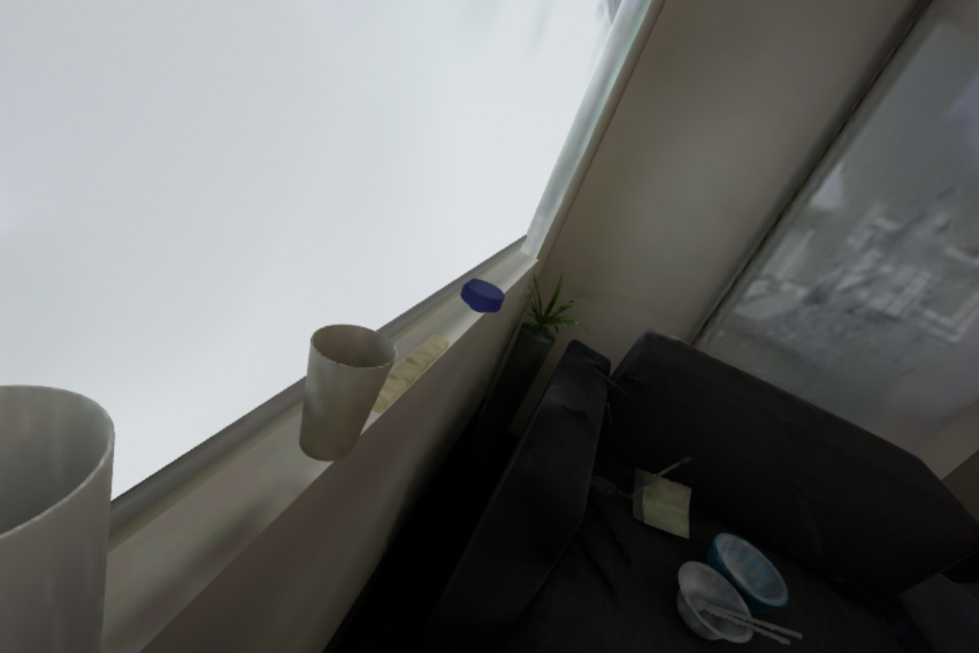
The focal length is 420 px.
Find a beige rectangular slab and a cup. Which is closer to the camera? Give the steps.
Beige rectangular slab: at (433, 348), depth: about 56.6 cm
Cup: at (336, 404), depth: about 33.6 cm
Comparison: 33.6 < 56.6
Closer to the camera: cup
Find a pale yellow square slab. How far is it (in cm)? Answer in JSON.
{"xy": [650, 505], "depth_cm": 104.4}
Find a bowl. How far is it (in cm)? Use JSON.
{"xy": [697, 574], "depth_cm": 90.3}
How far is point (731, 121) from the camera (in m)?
1.25
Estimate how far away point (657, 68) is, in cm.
125.9
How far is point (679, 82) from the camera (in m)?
1.25
